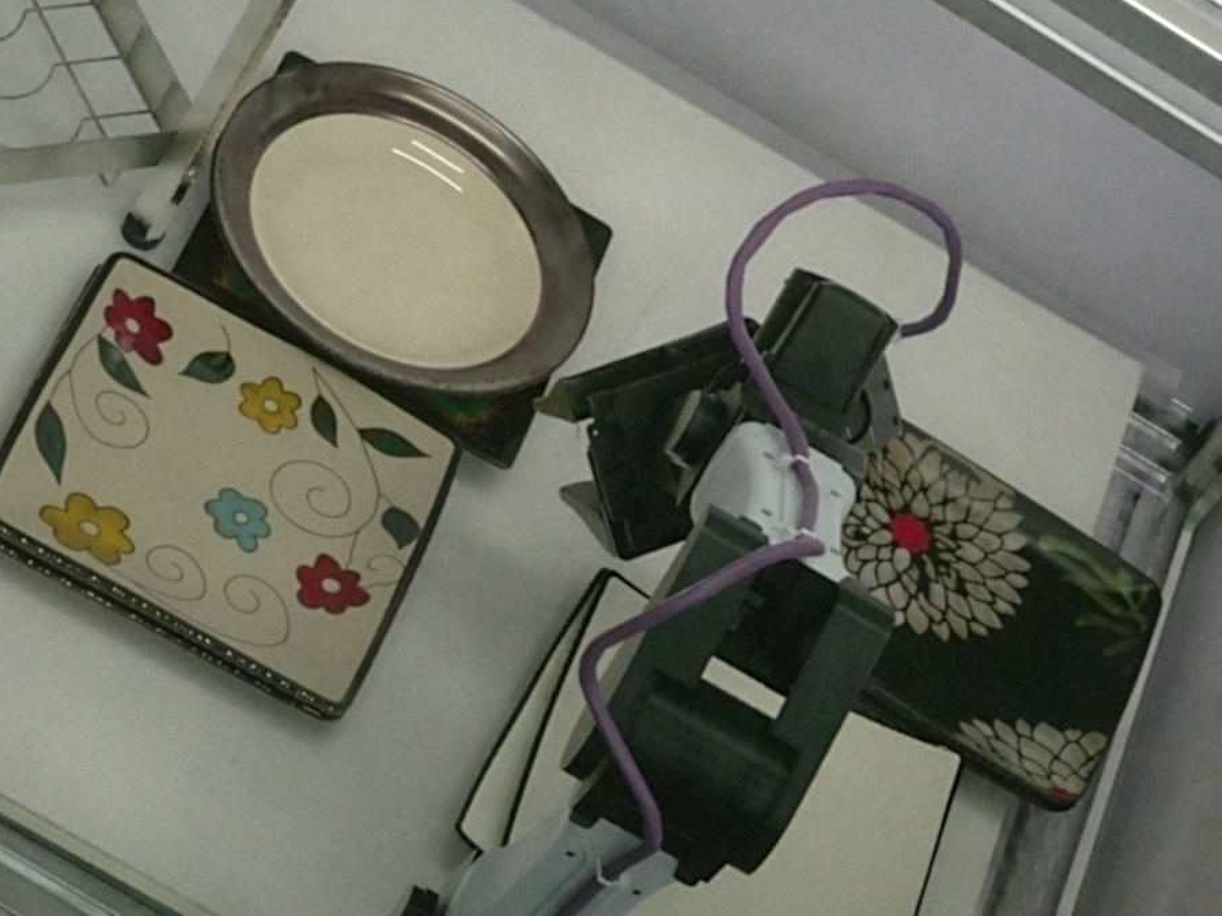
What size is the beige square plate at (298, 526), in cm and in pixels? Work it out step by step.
Real span ≈ 21.6 cm
Opposite edges: (38, 376), (411, 581)
Span in the image = √((411 − 38)² + (581 − 376)²) = 426 px
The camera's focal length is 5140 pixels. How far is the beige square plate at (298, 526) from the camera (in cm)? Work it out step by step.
Depth = focal length × real span / span in the image = 5140 × 21.6 / 426 = 260.6 cm
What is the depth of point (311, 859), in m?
2.51
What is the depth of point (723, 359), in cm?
250.9
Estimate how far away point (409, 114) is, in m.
2.82
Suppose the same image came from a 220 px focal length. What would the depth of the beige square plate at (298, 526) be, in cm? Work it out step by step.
Depth = focal length × real span / span in the image = 220 × 21.6 / 426 = 11.2 cm
